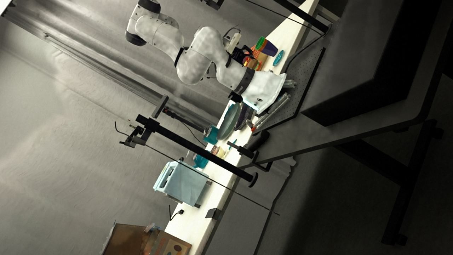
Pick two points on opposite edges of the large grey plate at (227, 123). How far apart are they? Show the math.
Physical size ≈ 23.6 cm
Opposite edges: (219, 140), (240, 104)
Apparent size = √((240 - 219)² + (140 - 104)²) = 42 px
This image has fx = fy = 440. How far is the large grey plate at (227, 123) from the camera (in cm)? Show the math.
Depth = focal length · physical size / apparent size = 440 · 23.6 / 42 = 247.2 cm
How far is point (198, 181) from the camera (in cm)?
225.7
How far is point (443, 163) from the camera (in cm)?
199.8
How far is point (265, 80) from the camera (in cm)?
177.0
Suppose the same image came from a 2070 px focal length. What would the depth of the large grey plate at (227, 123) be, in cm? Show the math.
Depth = focal length · physical size / apparent size = 2070 · 23.6 / 42 = 1163.1 cm
